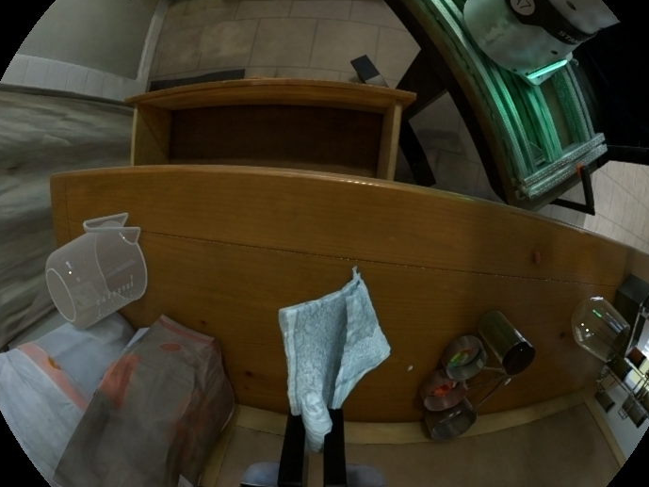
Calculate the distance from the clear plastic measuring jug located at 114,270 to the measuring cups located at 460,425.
0.591 meters
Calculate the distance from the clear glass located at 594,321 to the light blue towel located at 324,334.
0.444 meters
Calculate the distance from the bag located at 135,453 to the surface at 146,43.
1.694 meters
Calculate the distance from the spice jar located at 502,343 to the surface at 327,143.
0.445 meters
